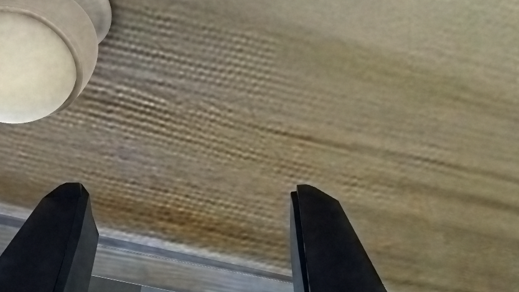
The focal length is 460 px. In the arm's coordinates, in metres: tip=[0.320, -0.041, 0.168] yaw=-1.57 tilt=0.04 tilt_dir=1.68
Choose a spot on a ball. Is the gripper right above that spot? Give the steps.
Ball: at (37, 71)
Going straight down, the gripper lands at: (211, 41)
Gap right in the picture ≈ -0.055 m
Gap up in the picture ≈ 0.023 m (measured in the arm's xy plane; from this camera angle, the point appears below the landing spot)
Picture right, in the arm's axes = (cos(yaw), sin(yaw)) = (cos(-1.57), sin(-1.57)) = (0.001, -1.000)
Picture up, in the arm's axes = (-sin(yaw), cos(yaw)) = (1.000, 0.001)
Move = gap right * picture right + gap up * picture up = -0.055 * (0.001, -1.000) + 0.023 * (1.000, 0.001) = (0.023, 0.055) m
Goal = tip + move = (0.320, -0.041) + (0.023, 0.055) = (0.343, 0.014) m
Distance to move = sqrt(0.023^2 + 0.055^2) = 0.060 m
Lined up (within 0.02 m)? 0.060 >= 0.02, so no
